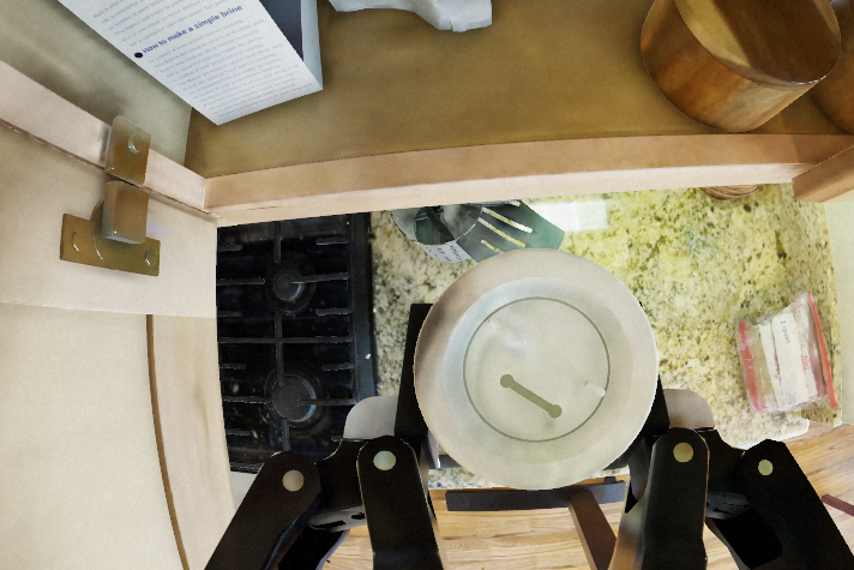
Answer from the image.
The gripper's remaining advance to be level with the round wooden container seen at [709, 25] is 11.1 cm.
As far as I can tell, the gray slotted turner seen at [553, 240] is 52.1 cm from the camera.
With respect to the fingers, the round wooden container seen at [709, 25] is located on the right.
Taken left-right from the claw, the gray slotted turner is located 5.6 cm right.
